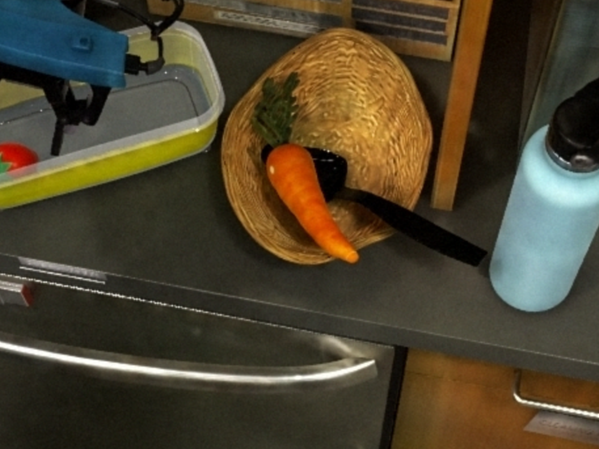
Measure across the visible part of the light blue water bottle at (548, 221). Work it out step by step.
Real span ≈ 7.0 cm
Edges: (506, 206), (592, 238)
Span in pixels = sqrt((592 - 506)^2 + (238 - 206)^2) = 92 px
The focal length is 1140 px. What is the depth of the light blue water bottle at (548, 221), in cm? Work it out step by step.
Distance from the camera = focal length * real span / span in pixels = 1140 * 7.0 / 92 = 86.7 cm
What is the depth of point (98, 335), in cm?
111.0
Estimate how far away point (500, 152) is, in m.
1.059
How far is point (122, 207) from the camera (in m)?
1.013
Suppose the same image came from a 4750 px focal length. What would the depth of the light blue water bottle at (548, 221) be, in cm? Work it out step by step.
Distance from the camera = focal length * real span / span in pixels = 4750 * 7.0 / 92 = 361.4 cm
